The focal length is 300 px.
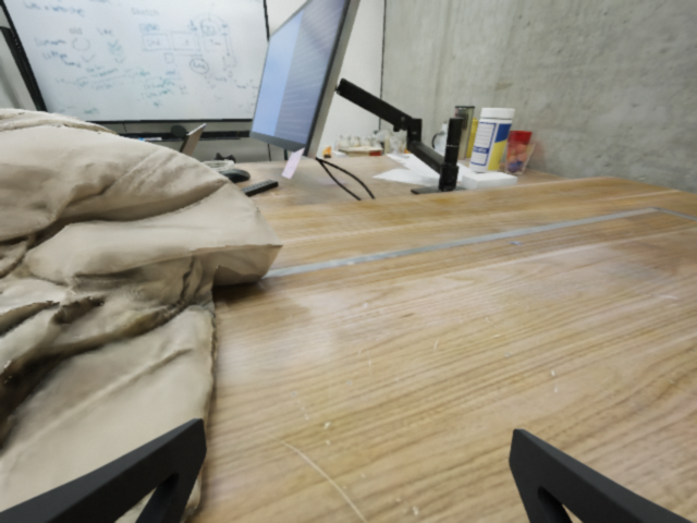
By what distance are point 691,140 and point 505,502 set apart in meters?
1.042

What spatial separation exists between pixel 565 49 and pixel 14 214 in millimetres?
1406

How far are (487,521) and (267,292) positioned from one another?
0.282 metres

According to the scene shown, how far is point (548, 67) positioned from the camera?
1.048m

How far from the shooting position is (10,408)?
0.524 feet

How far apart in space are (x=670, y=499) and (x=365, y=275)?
0.989 feet

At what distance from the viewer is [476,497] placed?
0.573 ft

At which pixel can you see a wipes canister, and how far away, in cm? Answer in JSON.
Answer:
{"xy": [493, 142], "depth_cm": 103.6}

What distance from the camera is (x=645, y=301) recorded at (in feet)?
1.127

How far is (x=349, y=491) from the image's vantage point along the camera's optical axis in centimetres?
17.7

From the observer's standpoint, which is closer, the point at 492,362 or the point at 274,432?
the point at 274,432

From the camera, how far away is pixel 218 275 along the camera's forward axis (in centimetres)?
34.2

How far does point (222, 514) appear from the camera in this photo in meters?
0.167

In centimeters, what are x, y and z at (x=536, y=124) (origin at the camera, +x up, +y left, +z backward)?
(51.8, -71.2, -112.0)

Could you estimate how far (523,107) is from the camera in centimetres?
116.3

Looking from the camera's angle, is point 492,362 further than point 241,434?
Yes

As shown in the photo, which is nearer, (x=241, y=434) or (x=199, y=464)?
(x=199, y=464)

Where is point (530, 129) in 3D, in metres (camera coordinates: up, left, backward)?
(0.512, -0.706, -1.144)
